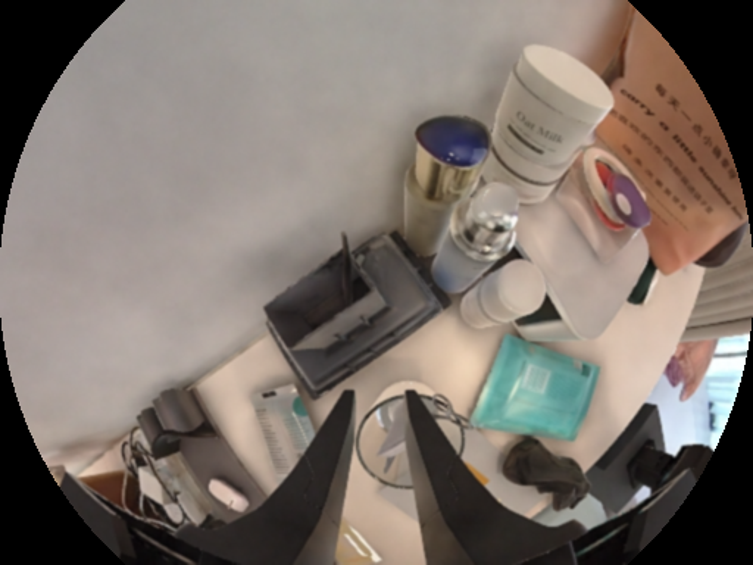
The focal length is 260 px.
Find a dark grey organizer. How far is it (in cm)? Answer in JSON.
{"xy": [338, 343], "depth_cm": 21.6}
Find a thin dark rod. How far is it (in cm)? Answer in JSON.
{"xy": [344, 253], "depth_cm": 13.9}
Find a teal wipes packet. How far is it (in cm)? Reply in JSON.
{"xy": [559, 390], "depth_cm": 22.0}
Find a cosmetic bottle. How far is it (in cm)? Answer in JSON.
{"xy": [480, 246], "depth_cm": 15.0}
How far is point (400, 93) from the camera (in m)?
0.112
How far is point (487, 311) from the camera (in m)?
0.187
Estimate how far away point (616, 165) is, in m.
0.149
